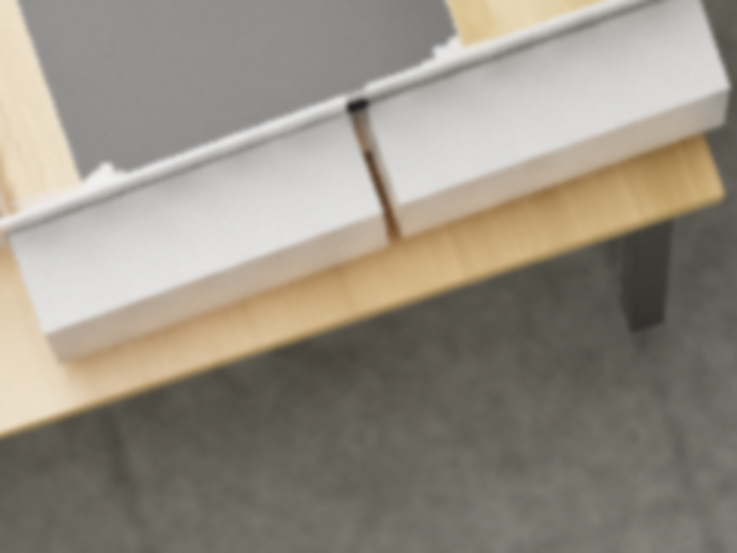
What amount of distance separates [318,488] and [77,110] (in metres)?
0.80

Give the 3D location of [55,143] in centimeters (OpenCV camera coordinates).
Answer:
(-30.6, -13.0, 467.0)

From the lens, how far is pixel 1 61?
4.69 m

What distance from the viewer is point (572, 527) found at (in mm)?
5312

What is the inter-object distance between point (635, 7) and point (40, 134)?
61.2cm

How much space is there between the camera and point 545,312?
536.6cm

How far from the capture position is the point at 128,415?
17.585ft

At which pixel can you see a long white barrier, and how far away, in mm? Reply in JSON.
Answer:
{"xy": [584, 110], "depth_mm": 4492}

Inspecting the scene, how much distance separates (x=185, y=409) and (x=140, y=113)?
2.473 feet

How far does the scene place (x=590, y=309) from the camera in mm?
5365

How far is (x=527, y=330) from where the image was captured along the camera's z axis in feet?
17.59

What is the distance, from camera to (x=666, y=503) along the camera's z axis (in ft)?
17.43

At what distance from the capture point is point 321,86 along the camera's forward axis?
4670mm

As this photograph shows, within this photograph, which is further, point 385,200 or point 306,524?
point 306,524

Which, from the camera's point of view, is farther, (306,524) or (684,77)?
(306,524)

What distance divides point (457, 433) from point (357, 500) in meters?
0.13

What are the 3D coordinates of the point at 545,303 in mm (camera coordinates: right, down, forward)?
(199, 31, 5368)
